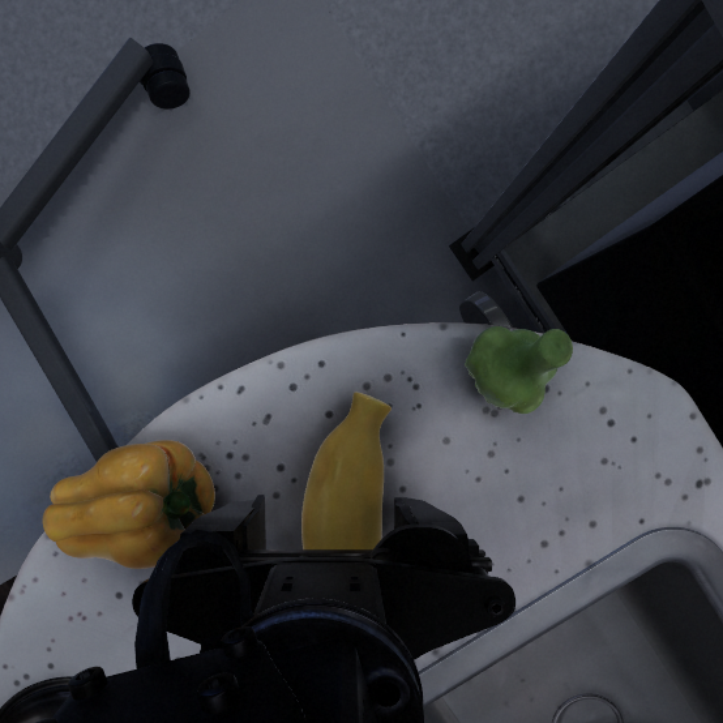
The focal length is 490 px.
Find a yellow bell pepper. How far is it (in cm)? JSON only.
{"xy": [135, 505], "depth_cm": 17.0}
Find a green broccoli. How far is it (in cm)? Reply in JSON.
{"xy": [500, 368], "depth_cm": 18.8}
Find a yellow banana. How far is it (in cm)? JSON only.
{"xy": [332, 523], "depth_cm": 18.8}
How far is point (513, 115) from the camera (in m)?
0.716
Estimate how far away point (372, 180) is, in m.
0.730
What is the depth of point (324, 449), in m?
0.196
